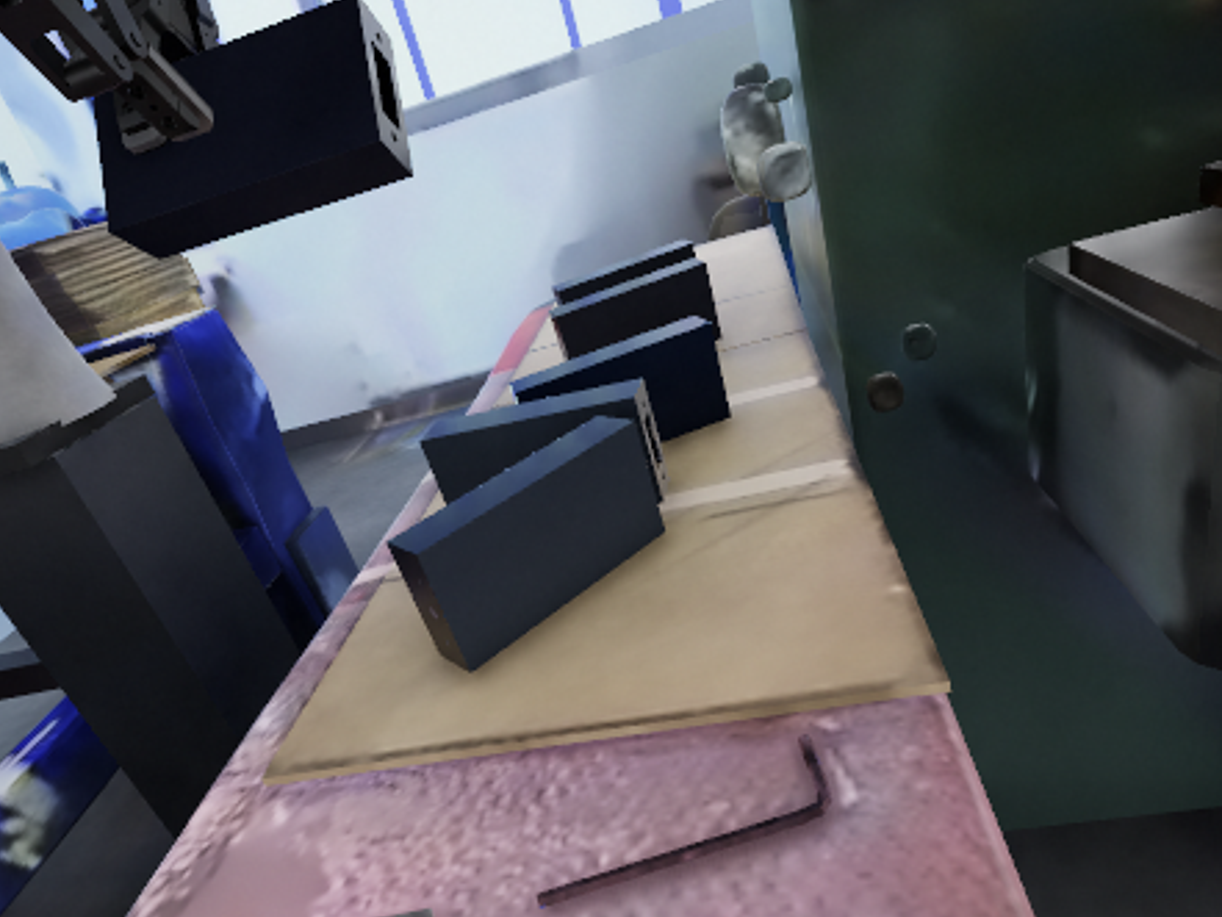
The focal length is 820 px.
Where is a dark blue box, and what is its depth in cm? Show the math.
Position in the image: (328, 114)
Endpoints: (102, 178), (398, 79)
Apparent size = √((398 − 102)² + (178 − 79)²) = 312 px
True size ≈ 15.9 cm
Distance from the camera = focal length × true size ÷ apparent size = 820 × 15.9 ÷ 312 = 41.8 cm
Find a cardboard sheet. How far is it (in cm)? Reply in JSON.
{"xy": [699, 619], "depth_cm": 42.7}
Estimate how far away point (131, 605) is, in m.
0.71
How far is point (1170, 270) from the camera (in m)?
0.53
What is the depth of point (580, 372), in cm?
59.9
